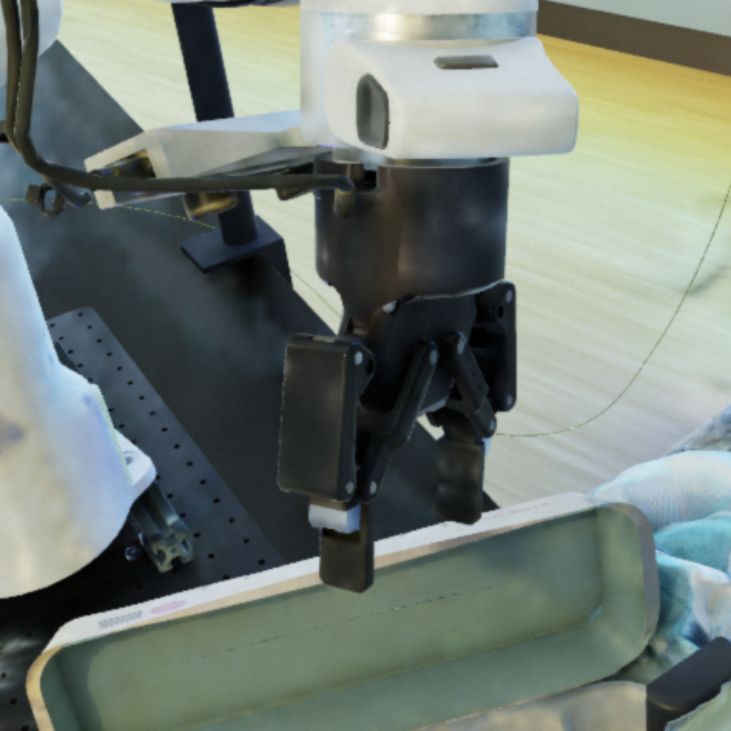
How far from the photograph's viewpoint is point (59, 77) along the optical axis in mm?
1716

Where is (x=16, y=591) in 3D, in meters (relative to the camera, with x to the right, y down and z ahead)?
(-0.214, 0.138, 0.880)

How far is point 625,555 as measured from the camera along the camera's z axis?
0.716m

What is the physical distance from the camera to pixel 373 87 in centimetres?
49.3

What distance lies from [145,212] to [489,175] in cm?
89.6

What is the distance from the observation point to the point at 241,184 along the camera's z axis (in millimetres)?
489

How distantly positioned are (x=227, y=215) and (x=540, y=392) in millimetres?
1280

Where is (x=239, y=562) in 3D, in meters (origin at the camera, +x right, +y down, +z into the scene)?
(-0.081, 0.127, 0.939)

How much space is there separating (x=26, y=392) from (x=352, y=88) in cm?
39.8

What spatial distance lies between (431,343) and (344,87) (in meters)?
0.106

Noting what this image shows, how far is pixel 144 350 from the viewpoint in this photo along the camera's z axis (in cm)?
119.1

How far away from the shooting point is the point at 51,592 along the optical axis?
3.022 ft

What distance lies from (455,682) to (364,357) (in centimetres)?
26.5

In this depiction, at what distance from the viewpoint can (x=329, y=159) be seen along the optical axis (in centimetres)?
55.6

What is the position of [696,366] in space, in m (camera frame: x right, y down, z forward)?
(0.549, 0.003, 2.486)

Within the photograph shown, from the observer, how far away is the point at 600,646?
736mm

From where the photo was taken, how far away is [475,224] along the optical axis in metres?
0.543
